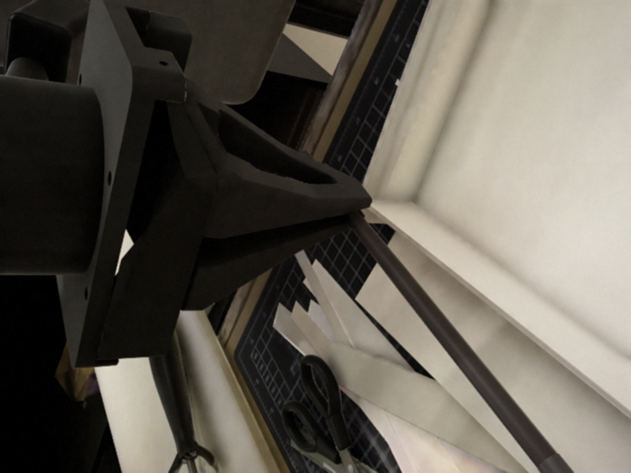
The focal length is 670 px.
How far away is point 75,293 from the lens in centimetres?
20.7

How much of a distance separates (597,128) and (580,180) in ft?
0.068

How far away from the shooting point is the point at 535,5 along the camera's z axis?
28.4 cm

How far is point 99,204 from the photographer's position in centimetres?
17.9

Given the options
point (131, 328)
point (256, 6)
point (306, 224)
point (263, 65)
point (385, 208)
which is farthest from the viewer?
point (263, 65)

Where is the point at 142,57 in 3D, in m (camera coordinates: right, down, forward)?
(-0.043, -0.044, 0.164)

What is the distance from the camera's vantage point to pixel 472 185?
30.9 cm

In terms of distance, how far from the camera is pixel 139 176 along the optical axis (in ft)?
0.745

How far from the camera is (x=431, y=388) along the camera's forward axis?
320mm

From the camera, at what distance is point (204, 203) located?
184 millimetres

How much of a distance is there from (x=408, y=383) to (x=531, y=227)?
0.102 m

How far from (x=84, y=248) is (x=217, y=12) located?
31.8 cm

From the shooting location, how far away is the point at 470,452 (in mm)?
299

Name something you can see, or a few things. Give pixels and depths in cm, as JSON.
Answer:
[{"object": "thin dark rod", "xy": [531, 448], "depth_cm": 17.4}, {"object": "black handled scissors", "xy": [337, 432], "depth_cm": 36.8}]

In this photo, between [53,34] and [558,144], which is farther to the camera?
[558,144]

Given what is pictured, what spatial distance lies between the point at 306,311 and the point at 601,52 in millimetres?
229

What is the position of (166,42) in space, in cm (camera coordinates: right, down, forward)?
(-4.5, -5.8, 20.1)

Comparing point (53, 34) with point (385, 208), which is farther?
point (385, 208)
